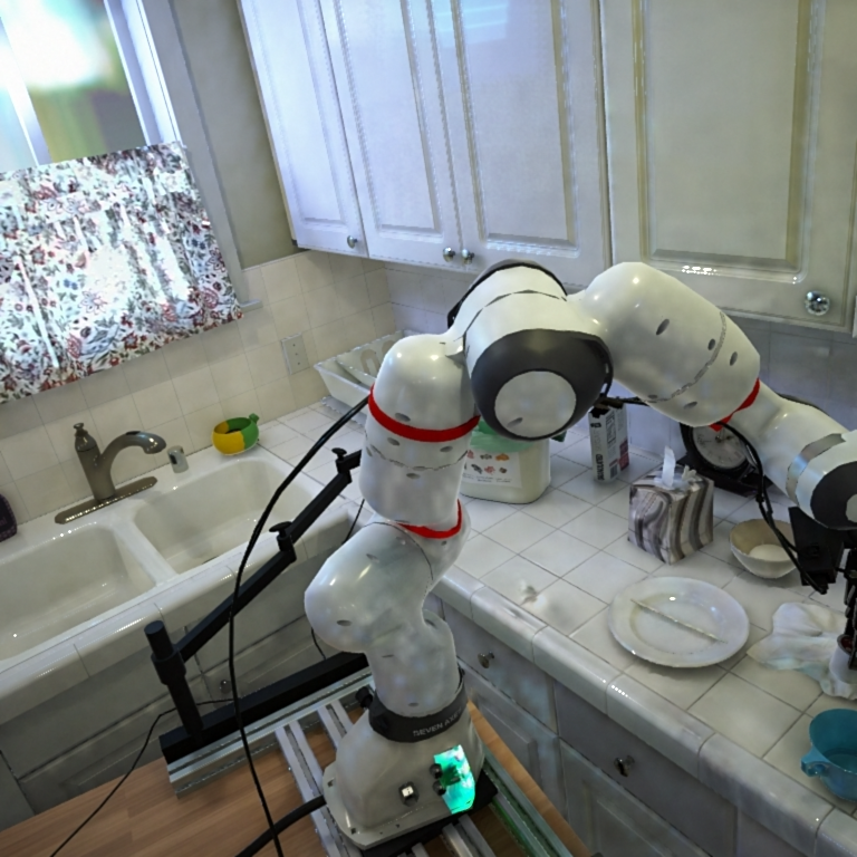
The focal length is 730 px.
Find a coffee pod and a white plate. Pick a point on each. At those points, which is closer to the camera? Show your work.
Coffee pod: at (844, 647), depth ≈ 92.3 cm
White plate: at (728, 613), depth ≈ 115.4 cm
Comparison: 92.3 < 115.4
Closer to the camera: coffee pod
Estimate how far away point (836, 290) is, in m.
0.92
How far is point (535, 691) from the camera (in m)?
1.28
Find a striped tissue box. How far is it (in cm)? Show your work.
Pixel: (664, 530)
Opposite edges: (629, 513), (712, 515)
Size in the image = √((712 - 629)² + (515 - 513)²) = 83 px
True size ≈ 14.6 cm
Depth = focal length · true size / size in the image = 730 · 14.6 / 83 = 128.4 cm
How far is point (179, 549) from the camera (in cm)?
195.9
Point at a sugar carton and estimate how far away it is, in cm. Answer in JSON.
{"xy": [605, 419], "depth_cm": 152.4}
